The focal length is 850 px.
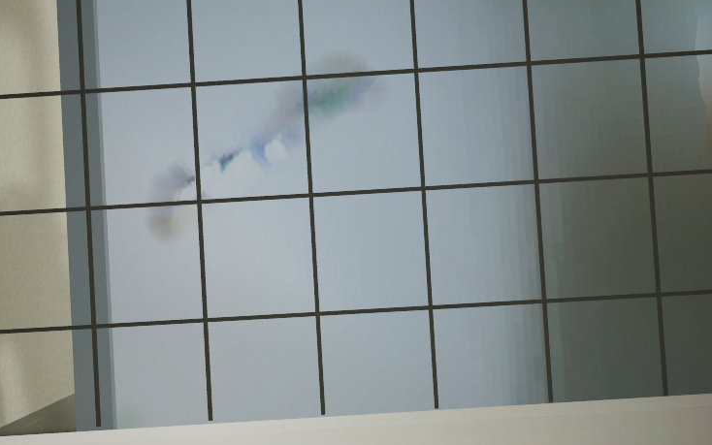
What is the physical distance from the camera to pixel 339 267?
41.7 cm

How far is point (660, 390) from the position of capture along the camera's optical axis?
1.356ft

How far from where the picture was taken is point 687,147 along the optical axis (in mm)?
418

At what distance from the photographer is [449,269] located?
417 mm

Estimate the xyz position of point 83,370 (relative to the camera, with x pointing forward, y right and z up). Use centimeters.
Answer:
(41.1, -13.2, -7.2)

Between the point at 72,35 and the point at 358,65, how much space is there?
0.141 metres

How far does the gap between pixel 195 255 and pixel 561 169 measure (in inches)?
7.30

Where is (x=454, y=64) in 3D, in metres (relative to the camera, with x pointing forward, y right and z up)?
(0.421, 0.049, 0.078)

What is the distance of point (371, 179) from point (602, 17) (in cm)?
14.0

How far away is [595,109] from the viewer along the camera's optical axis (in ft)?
1.375

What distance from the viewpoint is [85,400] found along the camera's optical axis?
16.15 inches

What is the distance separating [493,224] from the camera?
0.417m

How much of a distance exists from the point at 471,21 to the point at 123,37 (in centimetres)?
17.4

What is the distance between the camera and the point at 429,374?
0.415m

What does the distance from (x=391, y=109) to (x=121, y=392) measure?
19.3 centimetres

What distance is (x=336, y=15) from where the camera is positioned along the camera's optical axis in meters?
0.422

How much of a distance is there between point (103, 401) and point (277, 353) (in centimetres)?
8.7

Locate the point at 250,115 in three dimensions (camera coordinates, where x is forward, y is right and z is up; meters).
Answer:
(0.421, -0.052, 0.053)
